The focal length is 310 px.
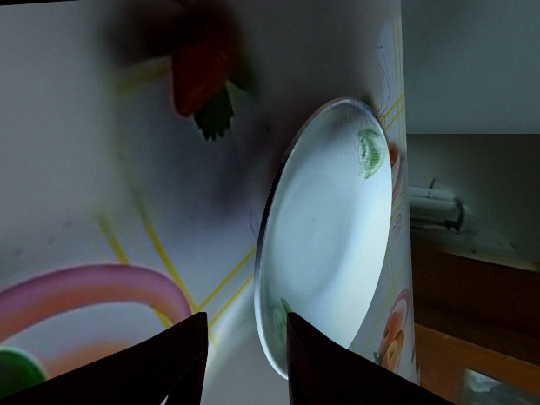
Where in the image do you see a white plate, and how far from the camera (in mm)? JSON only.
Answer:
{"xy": [325, 162], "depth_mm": 198}

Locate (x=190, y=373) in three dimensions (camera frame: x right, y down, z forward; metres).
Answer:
(-0.022, 0.047, 0.087)

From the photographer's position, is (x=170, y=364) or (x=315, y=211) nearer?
(x=170, y=364)

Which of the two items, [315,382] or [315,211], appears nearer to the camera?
[315,382]

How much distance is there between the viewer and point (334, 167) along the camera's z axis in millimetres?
208

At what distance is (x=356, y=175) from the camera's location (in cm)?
22.6

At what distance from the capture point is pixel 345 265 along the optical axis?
23.7 centimetres

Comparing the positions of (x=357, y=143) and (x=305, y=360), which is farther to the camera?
(x=357, y=143)

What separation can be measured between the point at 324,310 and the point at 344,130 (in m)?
0.120

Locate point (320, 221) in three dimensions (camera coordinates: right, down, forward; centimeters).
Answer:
(3.4, 1.2, 20.9)

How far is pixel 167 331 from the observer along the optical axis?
0.075 metres

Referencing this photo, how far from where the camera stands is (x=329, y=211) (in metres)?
0.217

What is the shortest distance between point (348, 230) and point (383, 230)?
0.033 meters

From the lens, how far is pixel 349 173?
22.1 centimetres

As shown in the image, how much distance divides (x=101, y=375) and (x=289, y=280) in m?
0.144

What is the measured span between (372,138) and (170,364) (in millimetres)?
189

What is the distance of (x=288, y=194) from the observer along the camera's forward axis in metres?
0.170

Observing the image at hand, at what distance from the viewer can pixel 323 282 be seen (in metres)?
0.221
